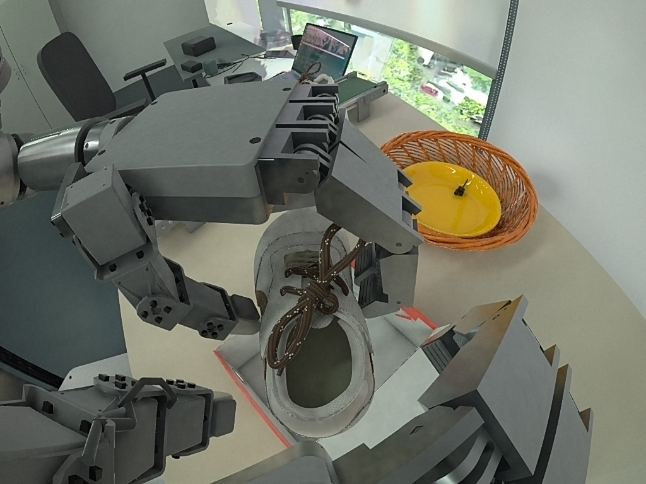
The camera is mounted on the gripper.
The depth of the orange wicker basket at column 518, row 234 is 16.4 inches.
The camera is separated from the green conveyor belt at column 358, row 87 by 28.4 inches.
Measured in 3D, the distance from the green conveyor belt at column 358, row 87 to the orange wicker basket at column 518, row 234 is 20.7 inches.
